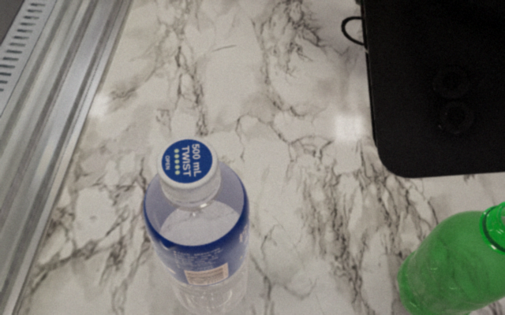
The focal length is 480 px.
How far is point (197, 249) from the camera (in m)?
0.26
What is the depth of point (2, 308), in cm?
41.2
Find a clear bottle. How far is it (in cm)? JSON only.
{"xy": [200, 281], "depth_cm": 29.9}
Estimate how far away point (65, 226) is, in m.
0.44
